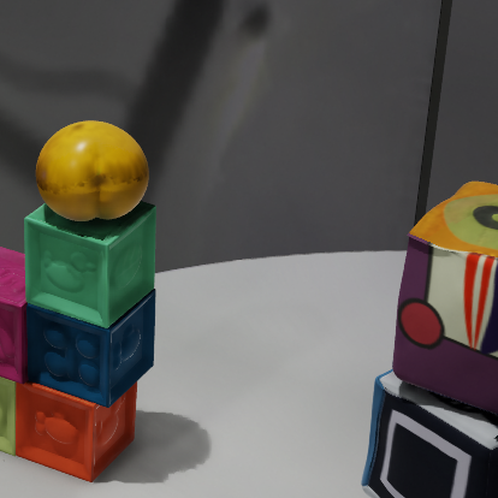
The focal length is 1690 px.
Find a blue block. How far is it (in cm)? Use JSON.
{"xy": [61, 365], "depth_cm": 97.4}
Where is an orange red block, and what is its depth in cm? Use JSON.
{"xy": [65, 436], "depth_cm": 99.3}
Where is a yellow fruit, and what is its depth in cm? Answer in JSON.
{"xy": [107, 178], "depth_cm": 90.6}
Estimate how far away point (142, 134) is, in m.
2.068
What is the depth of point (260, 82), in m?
1.950
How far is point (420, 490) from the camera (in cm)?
81.5
